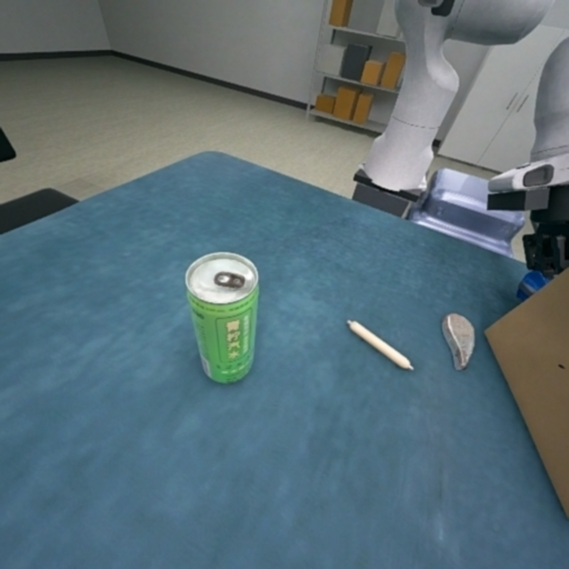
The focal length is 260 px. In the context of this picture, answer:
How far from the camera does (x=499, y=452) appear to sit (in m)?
0.28

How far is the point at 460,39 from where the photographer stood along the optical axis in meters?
0.49

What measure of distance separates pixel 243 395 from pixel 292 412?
56mm

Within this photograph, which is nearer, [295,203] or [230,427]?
[230,427]

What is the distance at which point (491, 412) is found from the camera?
30.6 centimetres

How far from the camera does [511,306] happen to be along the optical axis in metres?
0.43

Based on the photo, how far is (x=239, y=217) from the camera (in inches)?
20.13

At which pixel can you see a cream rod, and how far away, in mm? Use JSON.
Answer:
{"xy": [389, 351], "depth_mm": 331}

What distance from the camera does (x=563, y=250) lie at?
0.36 metres

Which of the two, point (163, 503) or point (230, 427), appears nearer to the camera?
point (163, 503)

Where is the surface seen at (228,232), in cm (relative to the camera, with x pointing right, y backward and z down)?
(-10.2, -47.4, -9.4)

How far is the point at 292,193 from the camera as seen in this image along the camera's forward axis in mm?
602

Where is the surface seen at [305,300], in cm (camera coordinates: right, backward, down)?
(3.0, -38.7, 2.4)

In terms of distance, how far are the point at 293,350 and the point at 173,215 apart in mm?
346

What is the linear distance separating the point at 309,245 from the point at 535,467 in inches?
15.65

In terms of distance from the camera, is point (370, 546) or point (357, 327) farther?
point (357, 327)

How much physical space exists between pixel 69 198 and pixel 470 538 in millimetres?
1324

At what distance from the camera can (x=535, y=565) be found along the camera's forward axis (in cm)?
22.0

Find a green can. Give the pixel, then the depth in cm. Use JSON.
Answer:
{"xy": [210, 291], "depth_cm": 19.5}
